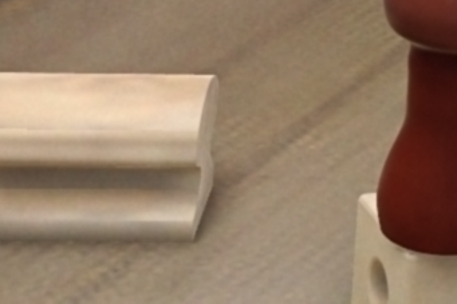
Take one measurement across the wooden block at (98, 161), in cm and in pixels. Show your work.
Physical size ~ 3.7 cm
Edges: (98, 241), (100, 73)
Apparent size = sqrt((100 - 98)**2 + (241 - 73)**2) = 168 px
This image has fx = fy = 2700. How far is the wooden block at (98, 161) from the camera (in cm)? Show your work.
Distance from the camera = focal length * physical size / apparent size = 2700 * 3.7 / 168 = 59.5 cm
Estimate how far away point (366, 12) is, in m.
0.721
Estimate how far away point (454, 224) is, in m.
0.508
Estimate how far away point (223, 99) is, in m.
0.660
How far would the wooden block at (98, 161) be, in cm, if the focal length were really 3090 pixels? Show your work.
Distance from the camera = focal length * physical size / apparent size = 3090 * 3.7 / 168 = 68.1 cm
